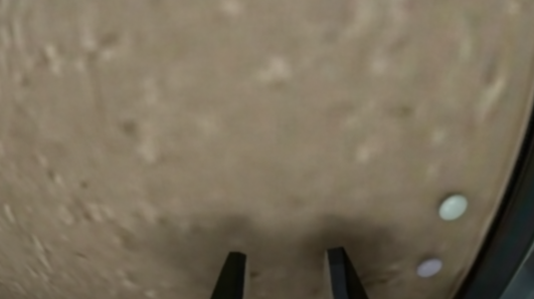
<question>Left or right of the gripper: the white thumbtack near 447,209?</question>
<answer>Easy: right.</answer>
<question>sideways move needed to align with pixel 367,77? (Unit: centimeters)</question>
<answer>Should be 1.9 cm right.</answer>
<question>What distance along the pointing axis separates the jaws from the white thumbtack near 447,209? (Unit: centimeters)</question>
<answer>Roughly 1.2 cm.</answer>
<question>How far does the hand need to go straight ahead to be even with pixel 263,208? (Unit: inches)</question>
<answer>0.7 in in the pointing direction.</answer>
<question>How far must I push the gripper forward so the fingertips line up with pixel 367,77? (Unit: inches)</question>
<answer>0.7 in ahead.</answer>
